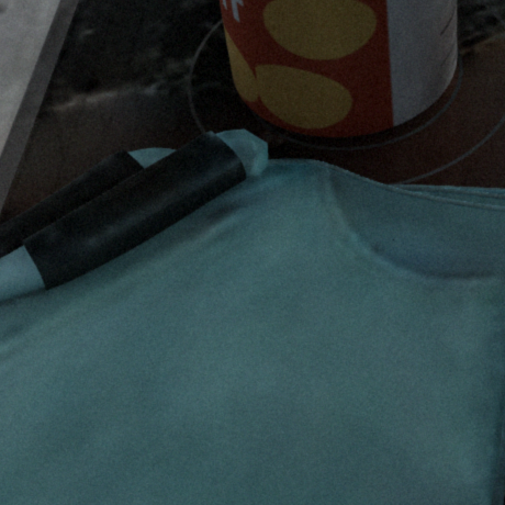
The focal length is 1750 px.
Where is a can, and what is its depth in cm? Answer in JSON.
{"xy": [350, 78], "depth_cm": 45.1}
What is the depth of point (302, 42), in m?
0.445
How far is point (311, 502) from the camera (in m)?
0.372
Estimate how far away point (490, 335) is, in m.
0.399
